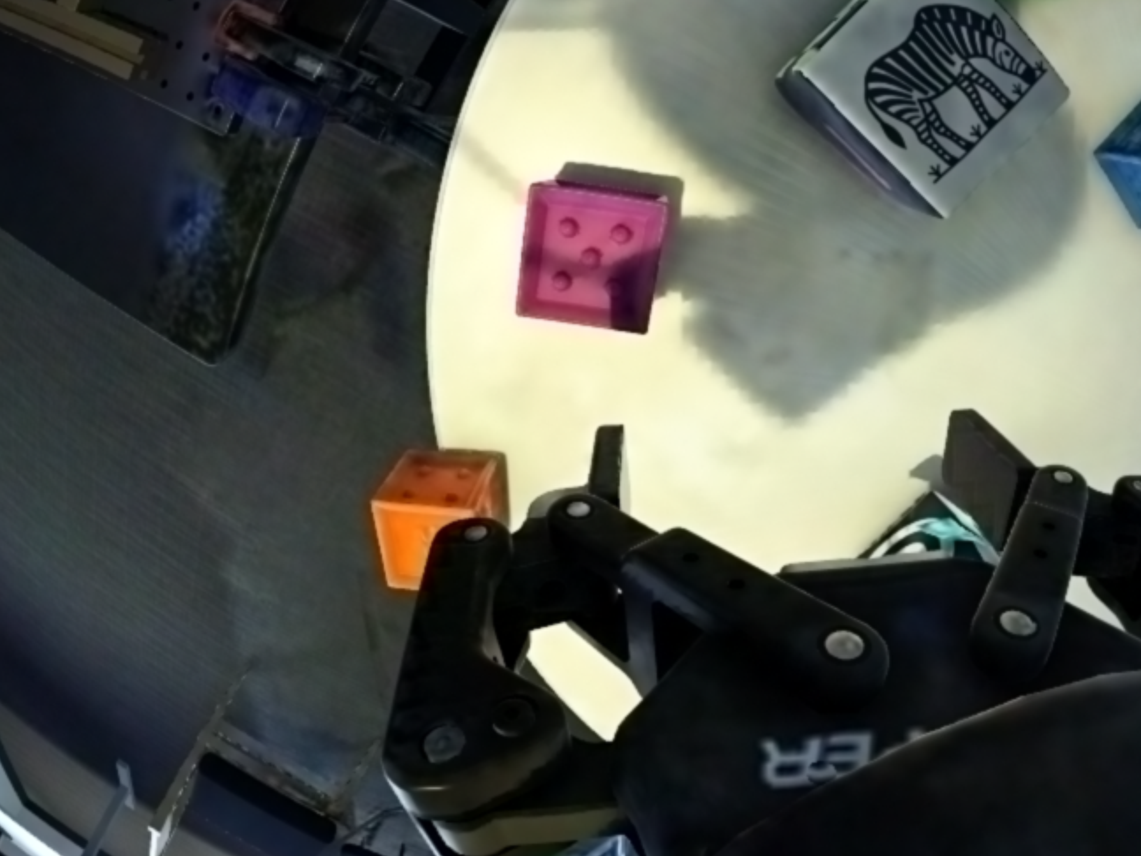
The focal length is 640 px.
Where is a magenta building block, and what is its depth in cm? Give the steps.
Location: (597, 268)
Edges: (522, 245), (658, 265)
Size in the image = sqrt((658 - 522)^2 + (265 - 245)^2) = 137 px
Physical size: about 5.3 cm
Distance = focal length * physical size / size in the image = 640 * 5.3 / 137 = 24.8 cm
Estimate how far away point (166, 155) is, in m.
0.28
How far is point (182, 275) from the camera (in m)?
0.32
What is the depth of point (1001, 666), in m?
0.07
